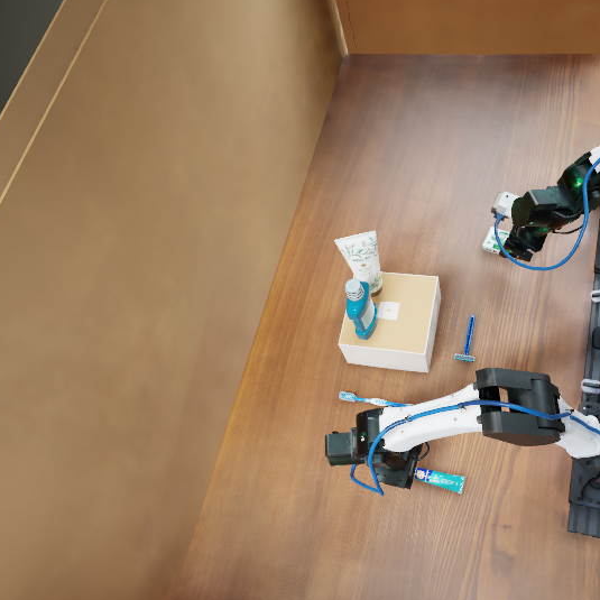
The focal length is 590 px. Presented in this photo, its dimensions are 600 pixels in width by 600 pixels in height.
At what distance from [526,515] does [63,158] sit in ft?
3.217

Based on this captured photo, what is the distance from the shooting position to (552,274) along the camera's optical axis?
1.270m

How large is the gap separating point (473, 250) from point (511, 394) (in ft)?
2.028

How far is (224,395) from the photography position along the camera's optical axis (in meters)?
1.299

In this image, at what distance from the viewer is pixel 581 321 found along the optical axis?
47.37 inches

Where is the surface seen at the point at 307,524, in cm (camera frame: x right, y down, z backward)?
(1.8, 46.1, -117.2)

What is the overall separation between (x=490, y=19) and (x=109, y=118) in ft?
3.577

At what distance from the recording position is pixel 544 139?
1.436 meters

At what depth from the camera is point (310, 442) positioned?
1.250 metres

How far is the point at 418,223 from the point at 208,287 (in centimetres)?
55.4

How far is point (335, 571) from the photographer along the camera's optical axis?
3.656 ft

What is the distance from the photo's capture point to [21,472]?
78.7 cm

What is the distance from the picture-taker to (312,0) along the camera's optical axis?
4.896ft

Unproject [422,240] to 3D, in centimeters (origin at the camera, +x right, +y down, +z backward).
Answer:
(29.7, -13.9, -140.1)

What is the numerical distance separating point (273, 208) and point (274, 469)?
1.984 ft

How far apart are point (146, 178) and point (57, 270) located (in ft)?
0.755

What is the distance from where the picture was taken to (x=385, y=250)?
4.649 ft

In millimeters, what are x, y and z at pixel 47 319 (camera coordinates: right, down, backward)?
(-330, 28, -807)
